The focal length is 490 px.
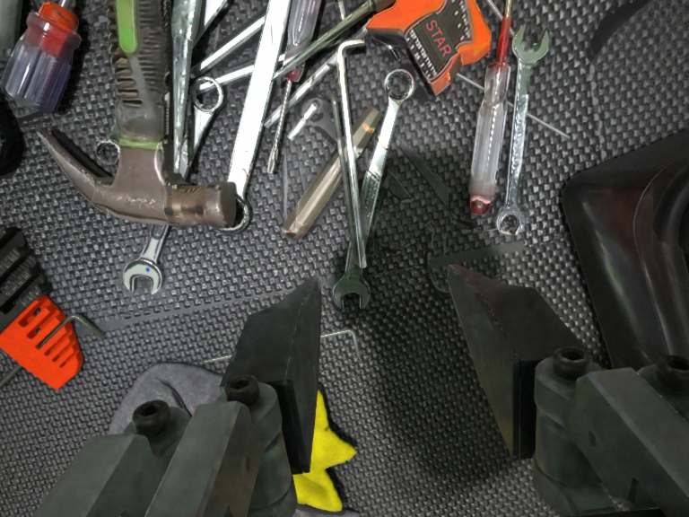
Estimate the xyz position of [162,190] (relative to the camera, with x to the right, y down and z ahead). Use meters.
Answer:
(-0.096, -0.036, 0.259)

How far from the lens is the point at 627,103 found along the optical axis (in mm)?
278

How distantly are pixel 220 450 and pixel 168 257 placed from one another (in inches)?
10.12

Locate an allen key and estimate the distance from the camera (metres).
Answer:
[66,319], 0.296 metres

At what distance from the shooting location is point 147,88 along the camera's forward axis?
9.68 inches

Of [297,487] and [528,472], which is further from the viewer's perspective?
[528,472]

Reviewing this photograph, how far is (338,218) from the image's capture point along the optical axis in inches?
11.46

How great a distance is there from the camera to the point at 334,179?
0.27 meters

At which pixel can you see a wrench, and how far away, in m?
[206, 112], 0.269 m

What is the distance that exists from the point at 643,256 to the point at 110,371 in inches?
11.77

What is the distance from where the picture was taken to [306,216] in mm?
277

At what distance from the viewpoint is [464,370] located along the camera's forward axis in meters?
0.31

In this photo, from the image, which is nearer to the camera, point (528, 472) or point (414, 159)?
point (414, 159)

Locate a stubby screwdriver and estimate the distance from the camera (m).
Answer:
(51, 45), 0.249 m

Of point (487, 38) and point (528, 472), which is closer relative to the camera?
point (487, 38)

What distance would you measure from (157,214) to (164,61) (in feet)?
0.25

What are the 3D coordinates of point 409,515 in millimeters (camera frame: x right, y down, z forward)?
(44, 176, 336)

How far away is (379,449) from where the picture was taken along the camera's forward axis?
0.33 m

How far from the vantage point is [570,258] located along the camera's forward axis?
298 millimetres

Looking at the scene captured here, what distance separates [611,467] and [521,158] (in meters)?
0.25
